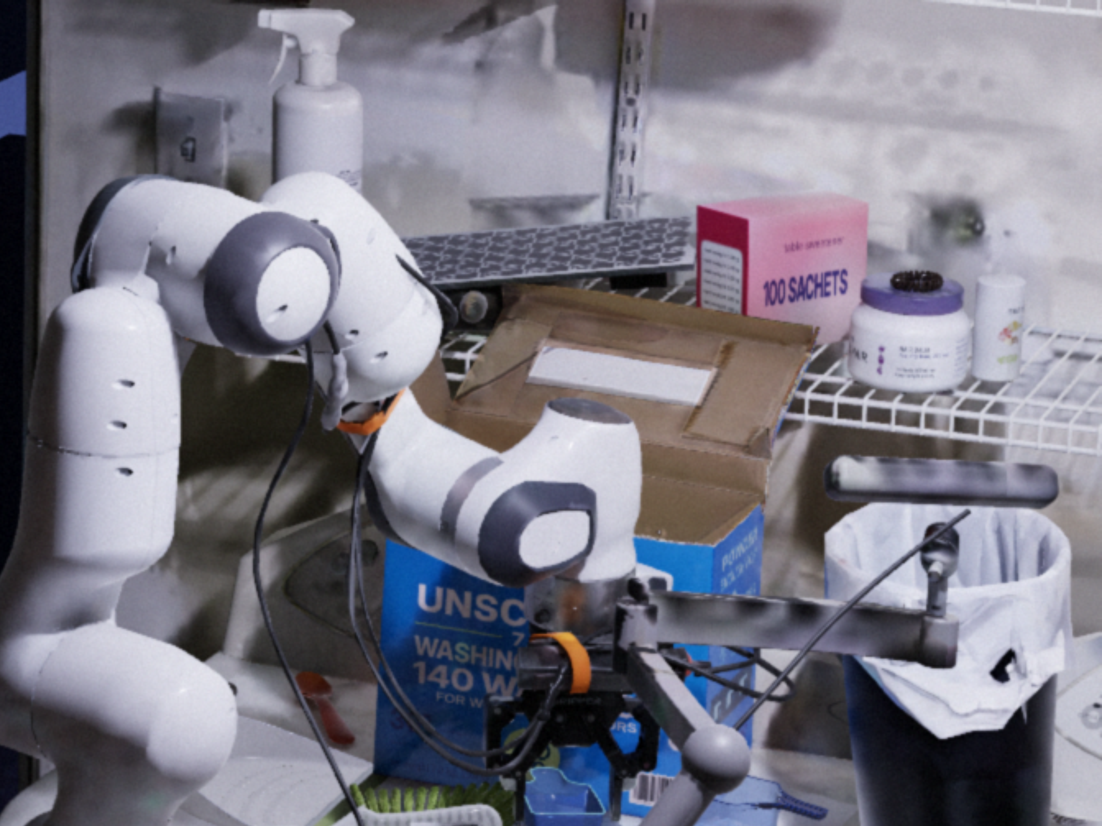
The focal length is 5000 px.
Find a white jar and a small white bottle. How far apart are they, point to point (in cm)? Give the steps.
White jar: pixel (882, 337), depth ~ 425.6 cm
Small white bottle: pixel (992, 301), depth ~ 429.0 cm
Gap in the image plane ~ 10.2 cm
Depth gap = 429.0 - 425.6 = 3.4 cm
Straight-line distance = sqrt(gap in the image plane**2 + depth gap**2) = sqrt(10.2**2 + 3.4**2) = 10.8 cm
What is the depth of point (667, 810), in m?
3.367
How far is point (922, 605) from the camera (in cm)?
386.1
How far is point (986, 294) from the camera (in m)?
4.292
